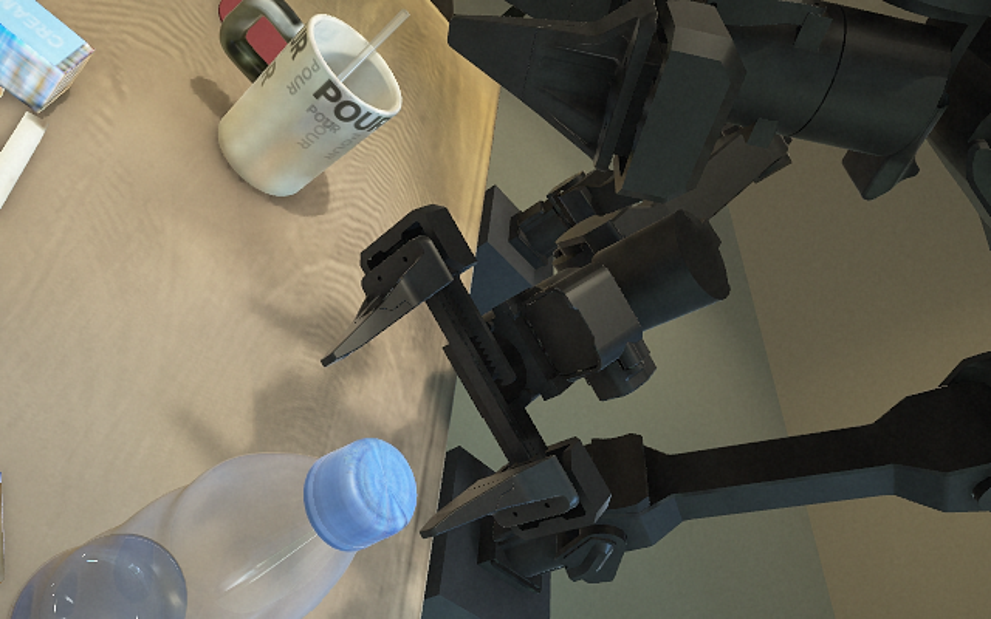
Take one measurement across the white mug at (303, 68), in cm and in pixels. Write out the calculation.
True size ≈ 14.0 cm
Edges: (218, 136), (354, 30)
Size in the image = sqrt((354 - 218)^2 + (136 - 30)^2) = 172 px
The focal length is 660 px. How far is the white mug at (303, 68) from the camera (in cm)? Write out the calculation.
Distance from the camera = focal length * true size / size in the image = 660 * 14.0 / 172 = 53.7 cm
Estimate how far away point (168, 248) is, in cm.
45.6
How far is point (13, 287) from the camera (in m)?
0.364
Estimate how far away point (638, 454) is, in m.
0.503
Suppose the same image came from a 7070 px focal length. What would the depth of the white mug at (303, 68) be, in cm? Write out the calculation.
Distance from the camera = focal length * true size / size in the image = 7070 * 14.0 / 172 = 575.5 cm
